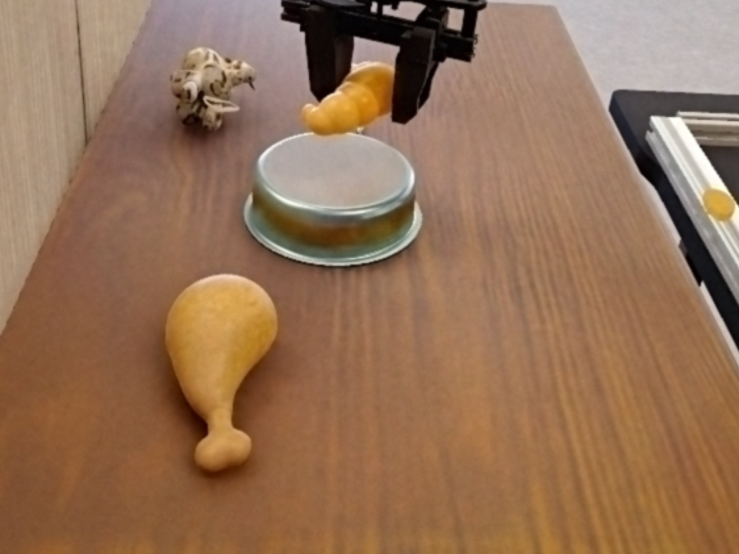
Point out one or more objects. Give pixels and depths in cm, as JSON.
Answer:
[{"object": "croissant", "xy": [366, 88], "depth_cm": 44.6}, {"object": "silver metal pot", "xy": [345, 224], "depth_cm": 45.7}, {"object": "brown toy chicken drumstick", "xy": [239, 332], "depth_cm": 37.8}, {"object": "spotted white toy", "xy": [201, 75], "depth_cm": 56.2}]

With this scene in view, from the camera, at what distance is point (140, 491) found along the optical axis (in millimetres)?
348

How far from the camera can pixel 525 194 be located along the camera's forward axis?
0.538 m

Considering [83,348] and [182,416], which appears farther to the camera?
[83,348]

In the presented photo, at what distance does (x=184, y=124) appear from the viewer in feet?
1.894

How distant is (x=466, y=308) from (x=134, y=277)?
16.7 cm

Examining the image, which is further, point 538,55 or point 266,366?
point 538,55

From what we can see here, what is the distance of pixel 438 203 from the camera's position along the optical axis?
0.524m

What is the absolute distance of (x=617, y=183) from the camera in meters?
0.554

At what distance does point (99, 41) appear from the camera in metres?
0.574

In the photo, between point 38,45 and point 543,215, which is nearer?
point 38,45

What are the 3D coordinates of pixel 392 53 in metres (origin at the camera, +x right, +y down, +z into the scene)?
(0.018, -0.171, 0.688)

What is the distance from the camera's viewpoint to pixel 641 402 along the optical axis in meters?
0.404

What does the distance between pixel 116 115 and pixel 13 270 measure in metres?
0.187

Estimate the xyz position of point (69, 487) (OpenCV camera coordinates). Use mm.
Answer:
(-116, 81, 348)

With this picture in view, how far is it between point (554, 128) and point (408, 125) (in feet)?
0.325

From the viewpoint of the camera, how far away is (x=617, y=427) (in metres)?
0.391

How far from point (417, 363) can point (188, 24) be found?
1.351 ft
